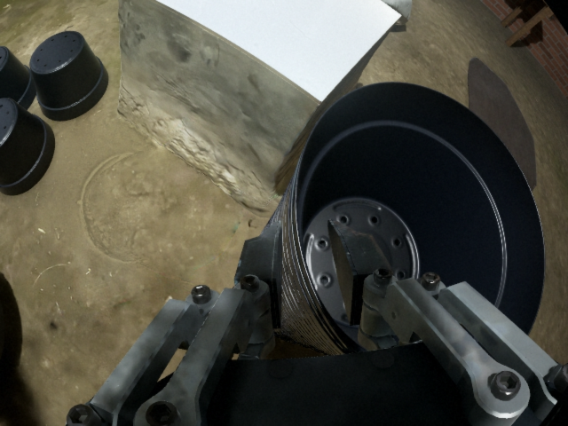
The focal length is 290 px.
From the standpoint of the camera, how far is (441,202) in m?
0.28

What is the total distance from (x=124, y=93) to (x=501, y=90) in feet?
5.89

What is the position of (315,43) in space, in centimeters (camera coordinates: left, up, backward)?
(-4.7, 25.0, -38.0)

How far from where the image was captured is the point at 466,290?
0.182ft

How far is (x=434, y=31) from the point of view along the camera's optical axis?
1220mm

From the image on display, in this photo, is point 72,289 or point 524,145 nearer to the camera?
point 72,289

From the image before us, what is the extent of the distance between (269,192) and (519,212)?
473 millimetres

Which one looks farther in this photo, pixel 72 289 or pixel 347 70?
pixel 72 289

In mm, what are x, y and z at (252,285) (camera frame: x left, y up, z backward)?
(8, -19, -73)

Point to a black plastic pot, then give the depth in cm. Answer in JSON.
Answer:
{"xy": [65, 92], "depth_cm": 52.3}

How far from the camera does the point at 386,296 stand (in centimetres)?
6.6

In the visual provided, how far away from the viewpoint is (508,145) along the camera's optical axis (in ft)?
3.43

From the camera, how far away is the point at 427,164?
0.27m

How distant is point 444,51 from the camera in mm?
1178

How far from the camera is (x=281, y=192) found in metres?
0.66

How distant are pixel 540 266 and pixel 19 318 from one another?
88.4cm

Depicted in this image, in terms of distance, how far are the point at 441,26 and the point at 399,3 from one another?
680mm

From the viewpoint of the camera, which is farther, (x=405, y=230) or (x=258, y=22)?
(x=258, y=22)
